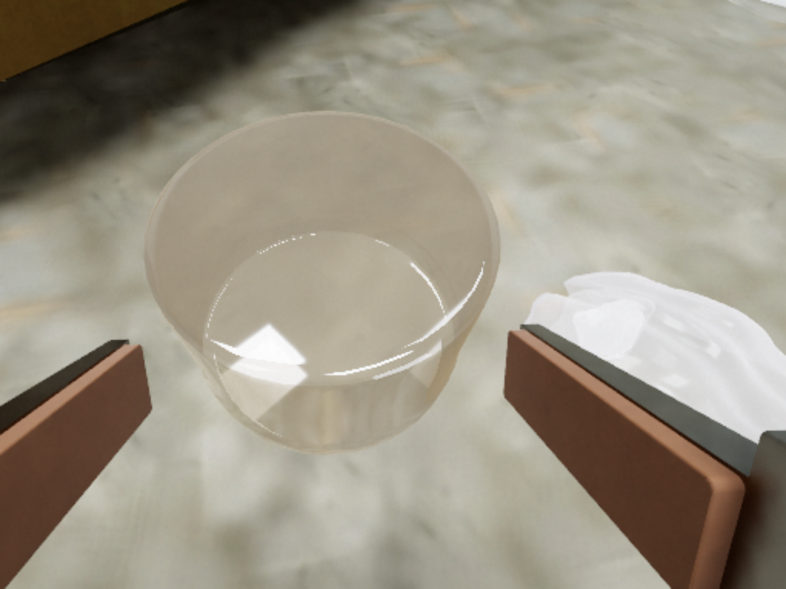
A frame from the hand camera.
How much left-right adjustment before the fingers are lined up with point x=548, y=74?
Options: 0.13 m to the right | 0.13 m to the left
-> 0.13 m to the right
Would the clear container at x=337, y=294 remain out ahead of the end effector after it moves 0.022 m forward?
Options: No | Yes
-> No
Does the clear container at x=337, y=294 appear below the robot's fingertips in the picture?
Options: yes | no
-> no
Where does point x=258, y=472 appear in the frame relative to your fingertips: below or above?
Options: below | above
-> below
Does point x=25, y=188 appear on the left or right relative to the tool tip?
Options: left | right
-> left
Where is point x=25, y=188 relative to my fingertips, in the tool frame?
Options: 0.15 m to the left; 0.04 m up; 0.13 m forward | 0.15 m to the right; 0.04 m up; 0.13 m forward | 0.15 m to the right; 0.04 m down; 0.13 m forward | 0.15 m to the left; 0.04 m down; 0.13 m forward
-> 0.15 m to the left; 0.04 m up; 0.13 m forward
